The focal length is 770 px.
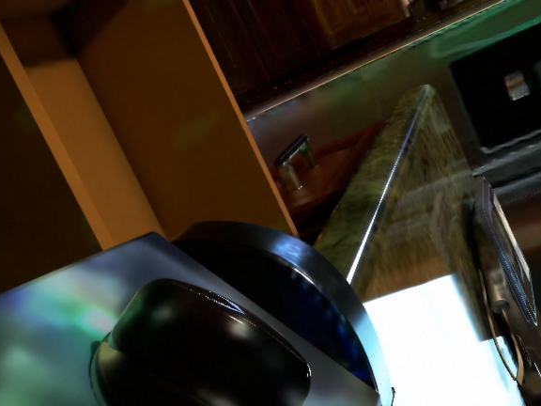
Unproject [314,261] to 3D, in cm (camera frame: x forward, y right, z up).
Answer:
(26.2, 1.5, -2.0)

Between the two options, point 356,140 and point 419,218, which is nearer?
point 419,218

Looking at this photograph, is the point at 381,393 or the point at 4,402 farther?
the point at 381,393

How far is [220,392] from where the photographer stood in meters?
0.187

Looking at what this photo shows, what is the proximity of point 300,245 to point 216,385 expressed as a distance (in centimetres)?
8.9

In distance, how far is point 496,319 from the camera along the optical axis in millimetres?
595

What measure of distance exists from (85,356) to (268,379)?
46 mm

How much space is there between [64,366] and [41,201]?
0.150 meters

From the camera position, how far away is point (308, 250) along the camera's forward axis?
0.267 m

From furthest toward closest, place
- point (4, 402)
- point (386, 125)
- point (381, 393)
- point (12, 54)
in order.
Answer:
point (386, 125)
point (12, 54)
point (381, 393)
point (4, 402)

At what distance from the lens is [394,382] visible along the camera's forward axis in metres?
0.297

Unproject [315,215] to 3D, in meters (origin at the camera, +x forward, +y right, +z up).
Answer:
(0.586, 0.034, -0.010)

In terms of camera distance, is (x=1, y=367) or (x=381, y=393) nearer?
(x=1, y=367)

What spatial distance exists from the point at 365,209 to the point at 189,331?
217 mm

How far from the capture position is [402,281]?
1.202 ft

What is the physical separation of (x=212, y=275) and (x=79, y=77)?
0.318 metres

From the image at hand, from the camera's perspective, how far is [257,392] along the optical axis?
187mm

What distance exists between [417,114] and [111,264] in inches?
17.64

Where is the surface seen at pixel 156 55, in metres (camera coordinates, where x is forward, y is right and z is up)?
(0.522, -0.077, 0.100)

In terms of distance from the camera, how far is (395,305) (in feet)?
1.114

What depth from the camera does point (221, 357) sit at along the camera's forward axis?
0.604ft

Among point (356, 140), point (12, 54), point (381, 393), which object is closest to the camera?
point (381, 393)

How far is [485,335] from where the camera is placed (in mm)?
522
